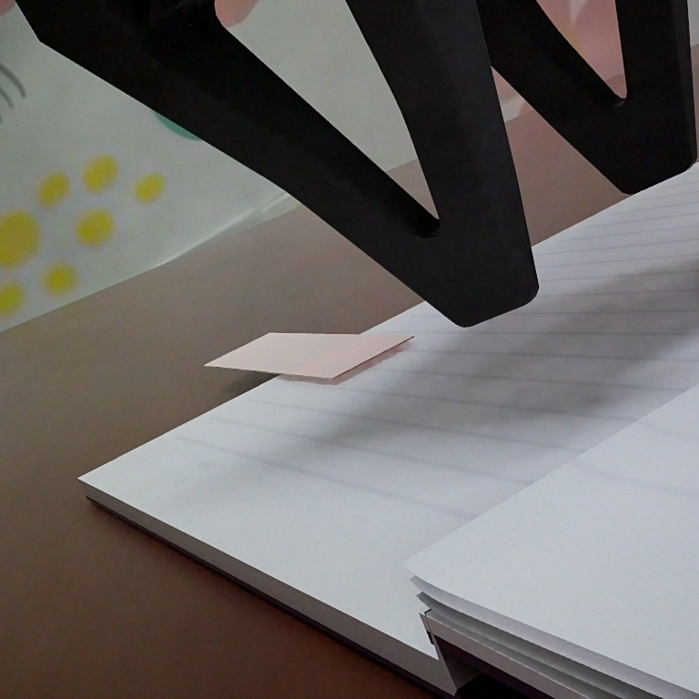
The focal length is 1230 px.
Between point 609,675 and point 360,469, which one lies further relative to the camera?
point 360,469

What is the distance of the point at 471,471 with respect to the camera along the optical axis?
0.490 ft

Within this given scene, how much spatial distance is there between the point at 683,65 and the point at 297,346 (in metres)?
0.11

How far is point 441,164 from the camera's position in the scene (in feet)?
0.52

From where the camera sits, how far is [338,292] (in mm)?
364

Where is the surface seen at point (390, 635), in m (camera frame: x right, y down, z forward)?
(0.004, 0.027, 0.115)

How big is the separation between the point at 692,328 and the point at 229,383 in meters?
0.15

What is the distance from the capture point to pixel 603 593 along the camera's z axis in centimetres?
8.7

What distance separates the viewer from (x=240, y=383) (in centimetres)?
28.9

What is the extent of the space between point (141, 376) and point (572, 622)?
0.29 meters

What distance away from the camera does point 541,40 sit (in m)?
0.21

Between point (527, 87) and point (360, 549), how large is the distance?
10.7 cm

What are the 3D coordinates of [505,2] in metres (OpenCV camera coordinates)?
(0.027, -0.061, 0.214)

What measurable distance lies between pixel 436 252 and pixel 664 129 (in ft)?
0.19

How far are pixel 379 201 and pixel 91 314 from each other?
46.6 centimetres

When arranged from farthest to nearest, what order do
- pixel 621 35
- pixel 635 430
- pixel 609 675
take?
pixel 621 35 → pixel 635 430 → pixel 609 675

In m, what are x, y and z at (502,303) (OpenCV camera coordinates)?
(0.021, -0.006, 0.169)

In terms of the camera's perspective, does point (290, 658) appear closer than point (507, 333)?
Yes

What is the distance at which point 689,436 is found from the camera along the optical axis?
0.356ft

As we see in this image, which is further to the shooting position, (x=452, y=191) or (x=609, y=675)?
(x=452, y=191)

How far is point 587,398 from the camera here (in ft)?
0.52

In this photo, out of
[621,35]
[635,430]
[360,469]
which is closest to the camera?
[635,430]

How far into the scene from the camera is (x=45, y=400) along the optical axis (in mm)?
390
